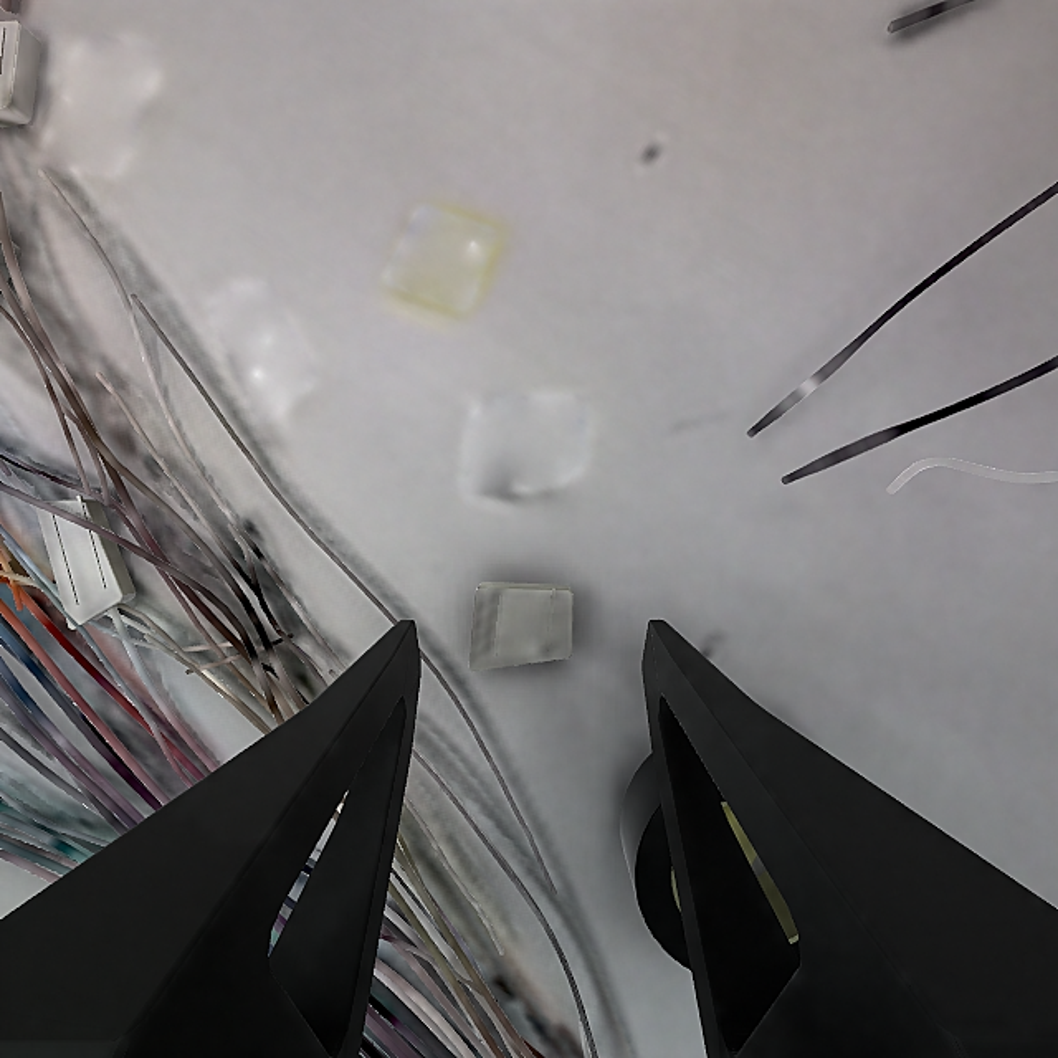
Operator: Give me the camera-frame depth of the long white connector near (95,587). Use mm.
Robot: 140 millimeters.
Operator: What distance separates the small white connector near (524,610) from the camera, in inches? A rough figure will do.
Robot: 5 inches.
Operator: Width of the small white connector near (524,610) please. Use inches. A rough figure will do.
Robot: 1 inch.
